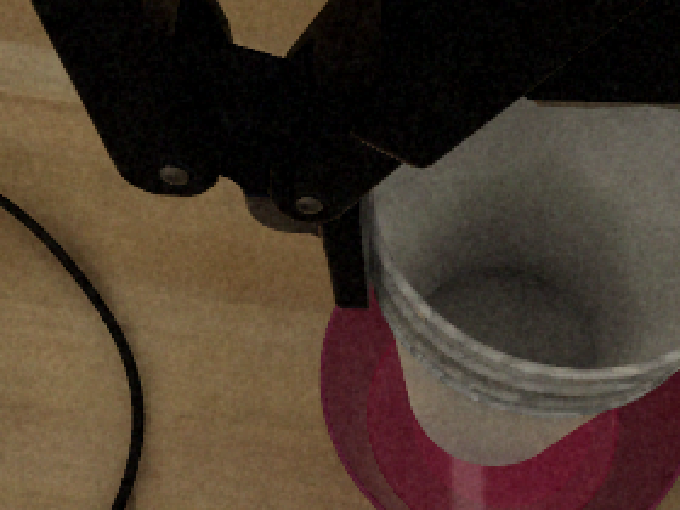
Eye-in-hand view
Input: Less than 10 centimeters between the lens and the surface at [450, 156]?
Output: No.
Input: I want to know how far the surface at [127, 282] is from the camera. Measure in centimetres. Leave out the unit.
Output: 30.3
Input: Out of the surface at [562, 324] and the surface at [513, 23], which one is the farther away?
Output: surface at [562, 324]
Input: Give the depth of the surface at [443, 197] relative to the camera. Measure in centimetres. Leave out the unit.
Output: 19.3
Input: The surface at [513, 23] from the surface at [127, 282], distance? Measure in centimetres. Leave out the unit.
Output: 24.8
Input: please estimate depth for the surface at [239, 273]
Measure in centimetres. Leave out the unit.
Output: 30.2
